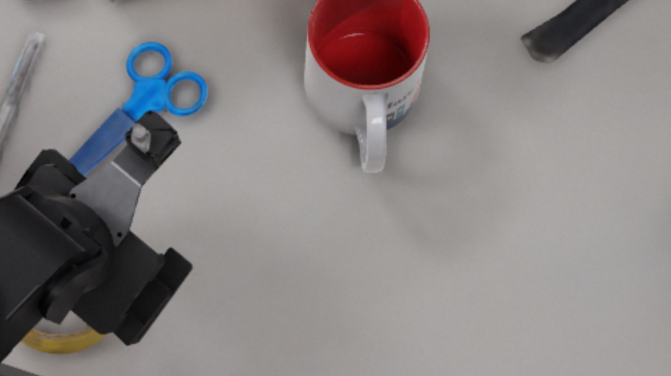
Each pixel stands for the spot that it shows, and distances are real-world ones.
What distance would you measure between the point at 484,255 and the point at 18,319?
1.332 ft

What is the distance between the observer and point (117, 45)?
273.6cm

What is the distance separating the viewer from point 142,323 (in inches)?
99.79

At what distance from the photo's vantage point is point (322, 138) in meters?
2.72

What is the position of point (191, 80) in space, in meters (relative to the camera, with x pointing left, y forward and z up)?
(0.100, 2.725, 0.075)

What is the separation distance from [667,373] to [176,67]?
40.1 cm

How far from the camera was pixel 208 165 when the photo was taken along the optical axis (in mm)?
2710

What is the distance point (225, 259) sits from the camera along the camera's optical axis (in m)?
2.69

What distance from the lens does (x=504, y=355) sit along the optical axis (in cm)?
267.3

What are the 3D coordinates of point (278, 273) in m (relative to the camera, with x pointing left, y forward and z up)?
(0.039, 2.686, -0.059)

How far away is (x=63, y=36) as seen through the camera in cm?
273.6

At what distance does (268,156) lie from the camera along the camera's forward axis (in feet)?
8.90

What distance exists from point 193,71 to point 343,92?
0.14 meters

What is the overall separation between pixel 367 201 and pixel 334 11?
133 millimetres

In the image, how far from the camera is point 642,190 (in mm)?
2717

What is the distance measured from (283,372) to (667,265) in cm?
27.5

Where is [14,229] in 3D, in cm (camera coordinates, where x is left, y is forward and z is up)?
(19.8, 242.7, -2.5)

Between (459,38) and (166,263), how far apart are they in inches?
12.88
